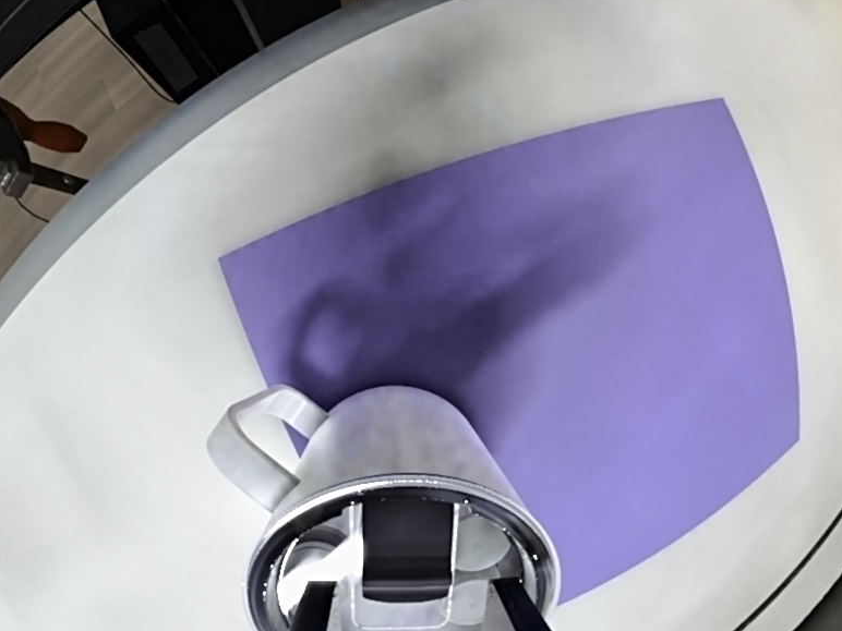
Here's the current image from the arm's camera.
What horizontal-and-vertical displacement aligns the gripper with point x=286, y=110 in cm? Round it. left: 6 cm, up: 18 cm
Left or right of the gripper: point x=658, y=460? right
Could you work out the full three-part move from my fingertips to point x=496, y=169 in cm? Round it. right: 5 cm, up: 15 cm, forward: 9 cm
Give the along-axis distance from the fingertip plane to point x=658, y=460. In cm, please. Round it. roughly 11 cm
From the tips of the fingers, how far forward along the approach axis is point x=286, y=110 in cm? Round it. roughly 9 cm
